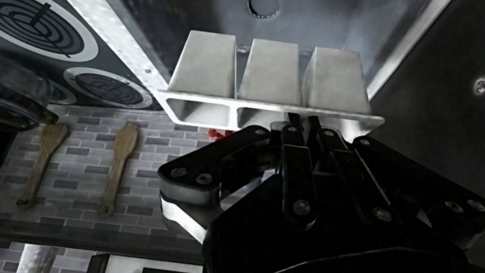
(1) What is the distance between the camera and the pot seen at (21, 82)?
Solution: 0.302 m.
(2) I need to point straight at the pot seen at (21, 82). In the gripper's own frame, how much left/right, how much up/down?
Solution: 0.328 m to the left; 0.021 m down.
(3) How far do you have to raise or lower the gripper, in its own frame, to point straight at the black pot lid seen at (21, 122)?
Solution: 0.069 m down.
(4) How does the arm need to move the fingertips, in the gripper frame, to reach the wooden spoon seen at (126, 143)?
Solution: 0.253 m to the left; 0.142 m down; 0.180 m forward.
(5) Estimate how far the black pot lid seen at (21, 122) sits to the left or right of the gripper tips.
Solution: 0.338 m to the left.
